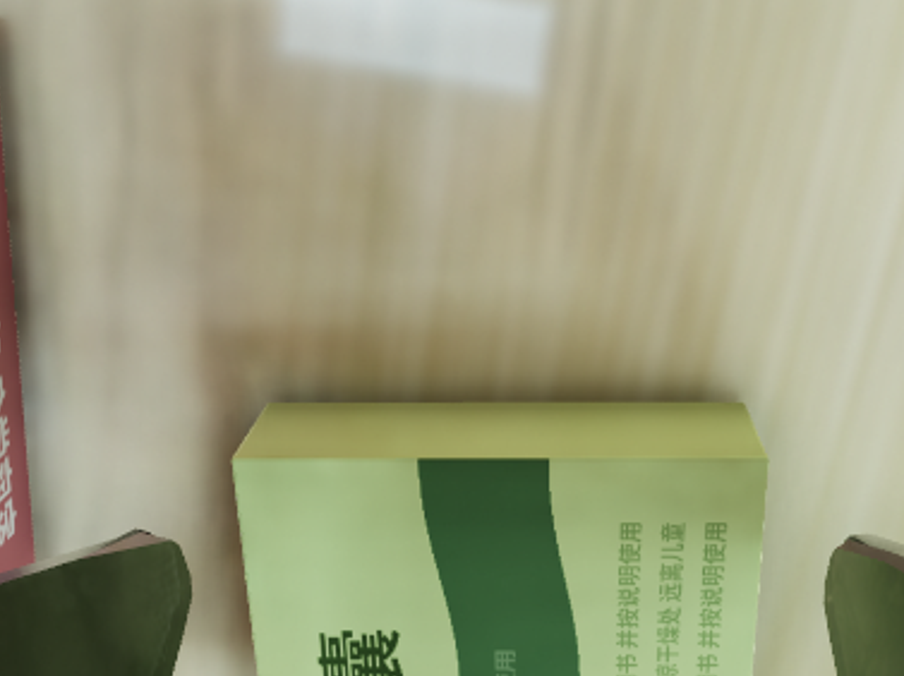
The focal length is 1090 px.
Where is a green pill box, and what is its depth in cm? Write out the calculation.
Location: (610, 564)
Edge pixels: (254, 654), (752, 654)
Size in the image = 752 - 254 = 498 px
Actual size ≈ 7.1 cm
Distance from the camera = focal length × actual size / size in the image = 1090 × 7.1 / 498 = 15.5 cm
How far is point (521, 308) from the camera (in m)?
0.157
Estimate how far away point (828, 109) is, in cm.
14.7
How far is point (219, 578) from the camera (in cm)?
17.4
